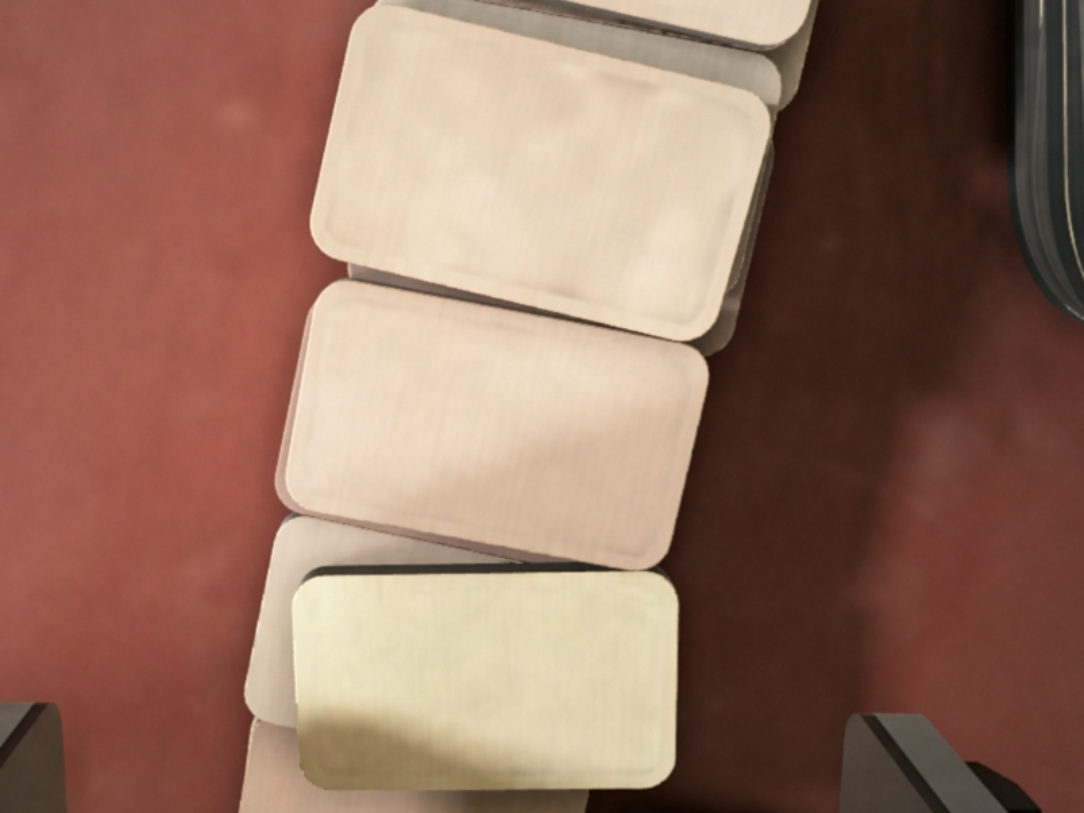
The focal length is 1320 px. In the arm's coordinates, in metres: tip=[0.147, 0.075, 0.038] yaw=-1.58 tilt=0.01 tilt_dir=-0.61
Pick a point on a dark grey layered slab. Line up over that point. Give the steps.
Dark grey layered slab: at (1057, 80)
Spot straight below the gripper: (448, 709)
Error right in the picture ≈ 0.069 m
Error up in the picture ≈ 0.077 m
Picture right, in the arm's axes = (cos(yaw), sin(yaw)) = (cos(-1.58), sin(-1.58)) = (-0.009, -1.000)
Picture up, in the arm's axes = (-sin(yaw), cos(yaw)) = (1.000, -0.009)
Move = error right · picture right + error up · picture up = 0.069 · (-0.009, -1.000) + 0.077 · (1.000, -0.009) = (0.076, -0.070) m
Target = tip + move = (0.147, 0.075) + (0.076, -0.070) = (0.223, 0.005) m
Length of the move = √(0.076² + (-0.070)²) = 0.103 m
Lined up before moving (within 0.02 m)? 0.103 ≥ 0.02, so no
